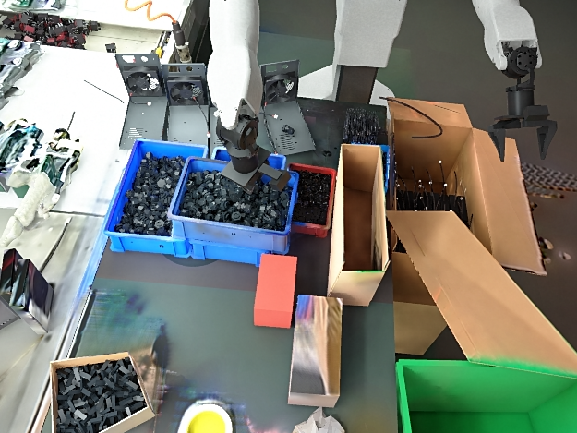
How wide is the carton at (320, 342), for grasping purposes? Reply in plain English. Roughly 0.097 metres.
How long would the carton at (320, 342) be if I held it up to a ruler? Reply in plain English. About 0.218 metres.
